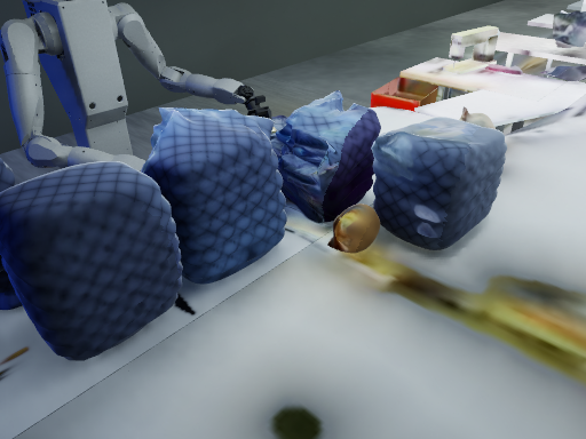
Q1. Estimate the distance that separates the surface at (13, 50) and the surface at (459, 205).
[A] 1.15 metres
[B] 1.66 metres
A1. B

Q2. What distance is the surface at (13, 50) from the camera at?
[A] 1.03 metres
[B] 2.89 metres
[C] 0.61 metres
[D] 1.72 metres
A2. D

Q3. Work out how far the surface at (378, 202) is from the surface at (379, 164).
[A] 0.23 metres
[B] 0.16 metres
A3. B

